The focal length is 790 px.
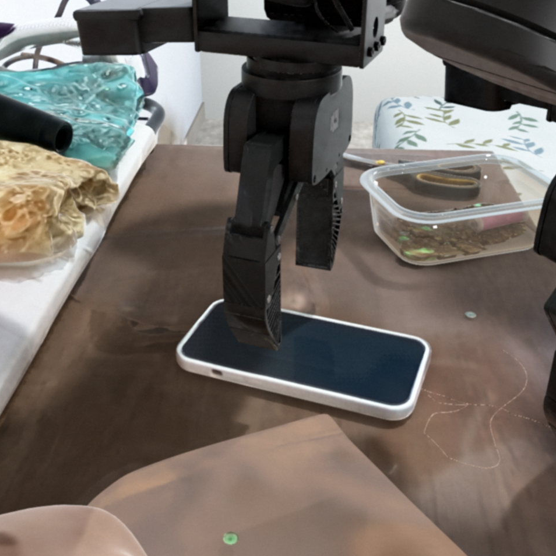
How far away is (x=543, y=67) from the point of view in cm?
23.8

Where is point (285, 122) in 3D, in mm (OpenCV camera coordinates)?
(4, -85, 426)

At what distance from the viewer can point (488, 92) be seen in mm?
404

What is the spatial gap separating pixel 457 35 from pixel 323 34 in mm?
179

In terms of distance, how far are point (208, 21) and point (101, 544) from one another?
1.059 ft

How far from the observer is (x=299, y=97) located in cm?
41.6

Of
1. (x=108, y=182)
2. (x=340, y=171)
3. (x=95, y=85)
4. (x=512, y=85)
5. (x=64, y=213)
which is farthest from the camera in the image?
(x=95, y=85)

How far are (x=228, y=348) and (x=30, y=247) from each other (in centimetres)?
15.1

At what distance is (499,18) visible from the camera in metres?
0.23

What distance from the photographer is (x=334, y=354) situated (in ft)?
1.70

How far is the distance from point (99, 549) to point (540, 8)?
191 mm

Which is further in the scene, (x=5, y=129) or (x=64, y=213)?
(x=5, y=129)

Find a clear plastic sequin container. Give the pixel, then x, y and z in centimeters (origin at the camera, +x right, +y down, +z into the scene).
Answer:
(407, 204), at (11.7, -6.7, 70.8)

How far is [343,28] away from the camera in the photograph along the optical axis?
42.3 cm

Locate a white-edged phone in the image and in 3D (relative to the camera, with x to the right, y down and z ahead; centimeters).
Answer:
[323, 365], at (2.9, 5.6, 50.7)

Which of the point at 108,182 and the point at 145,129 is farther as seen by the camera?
the point at 145,129

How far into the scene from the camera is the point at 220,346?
524mm

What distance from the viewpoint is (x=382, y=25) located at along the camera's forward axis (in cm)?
41.9

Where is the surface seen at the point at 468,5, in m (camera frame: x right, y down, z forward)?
(0.059, -0.084, 0.242)
